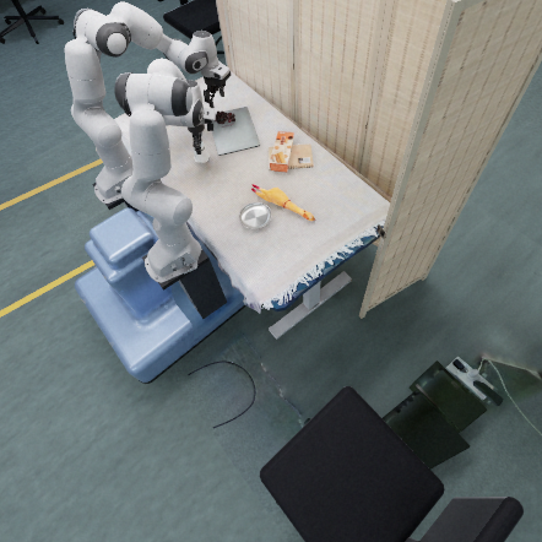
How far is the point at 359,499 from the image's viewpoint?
141.5cm

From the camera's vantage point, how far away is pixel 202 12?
120.04 inches

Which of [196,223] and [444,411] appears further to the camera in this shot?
[444,411]

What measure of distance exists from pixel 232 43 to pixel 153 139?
50.38 inches

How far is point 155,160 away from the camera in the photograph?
3.727 feet

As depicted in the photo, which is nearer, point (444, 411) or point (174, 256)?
point (174, 256)

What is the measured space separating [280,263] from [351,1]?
3.249ft

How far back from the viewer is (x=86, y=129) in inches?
57.43

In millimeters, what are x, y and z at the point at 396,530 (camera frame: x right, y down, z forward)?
(416, 850, 1366)

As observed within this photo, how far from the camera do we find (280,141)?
178.6 centimetres

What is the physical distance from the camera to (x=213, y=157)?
6.064 feet

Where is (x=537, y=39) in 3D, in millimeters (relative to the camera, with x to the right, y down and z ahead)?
(724, -628, 1009)

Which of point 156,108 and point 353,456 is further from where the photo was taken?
point 353,456

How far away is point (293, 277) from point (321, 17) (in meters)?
1.038

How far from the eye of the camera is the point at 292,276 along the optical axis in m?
1.513

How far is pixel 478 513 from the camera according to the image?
1033mm

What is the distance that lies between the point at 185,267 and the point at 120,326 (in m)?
0.636
